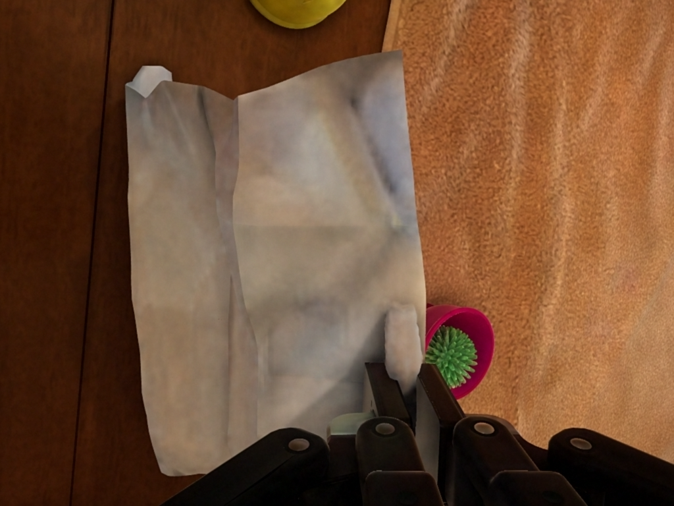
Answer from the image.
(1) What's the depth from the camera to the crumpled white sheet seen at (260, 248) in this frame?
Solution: 14.7 cm
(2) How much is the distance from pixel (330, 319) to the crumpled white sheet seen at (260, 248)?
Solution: 3.1 cm
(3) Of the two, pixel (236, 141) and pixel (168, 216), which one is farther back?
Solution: pixel (168, 216)
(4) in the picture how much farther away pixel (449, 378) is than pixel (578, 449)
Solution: 23.0 cm
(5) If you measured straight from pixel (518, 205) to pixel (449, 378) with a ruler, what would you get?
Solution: 13.4 cm
